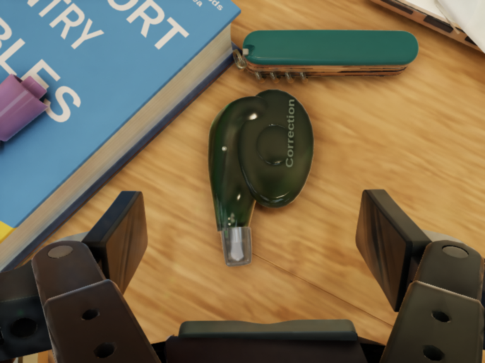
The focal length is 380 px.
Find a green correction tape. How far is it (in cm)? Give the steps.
Location: (254, 156)
Endpoints: (252, 95), (269, 207)
Size in the image = √((269 − 252)² + (207 − 95)²) = 113 px
True size ≈ 5.5 cm
Distance from the camera = focal length × true size / size in the image = 380 × 5.5 / 113 = 18.5 cm
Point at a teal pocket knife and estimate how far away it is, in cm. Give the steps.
Location: (334, 51)
Endpoints: (233, 56), (416, 56)
Size in the image = 416 − 233 = 183 px
True size ≈ 9.1 cm
Distance from the camera = focal length × true size / size in the image = 380 × 9.1 / 183 = 18.9 cm
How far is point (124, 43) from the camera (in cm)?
16.8
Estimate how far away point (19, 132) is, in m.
0.162
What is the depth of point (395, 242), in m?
0.099
